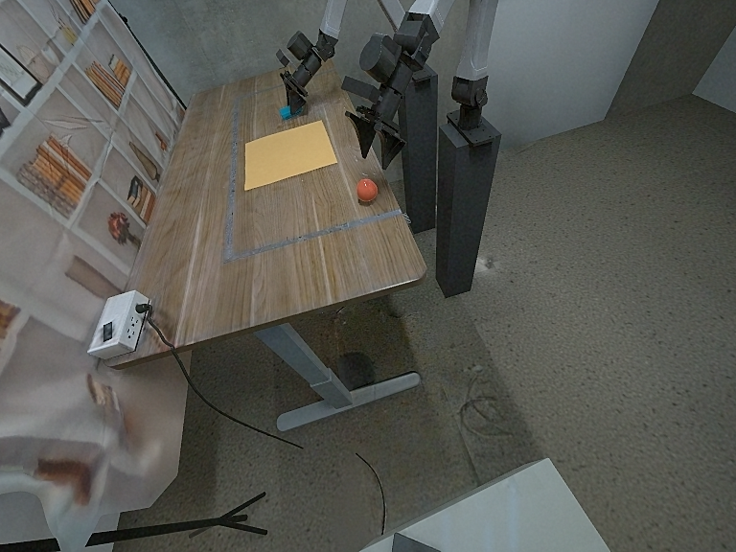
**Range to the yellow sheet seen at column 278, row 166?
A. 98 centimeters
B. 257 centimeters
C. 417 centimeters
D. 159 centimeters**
A

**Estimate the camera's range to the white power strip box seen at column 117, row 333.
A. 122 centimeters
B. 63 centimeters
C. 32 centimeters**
B

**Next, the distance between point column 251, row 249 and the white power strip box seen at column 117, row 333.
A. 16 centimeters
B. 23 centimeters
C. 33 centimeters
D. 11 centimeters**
C

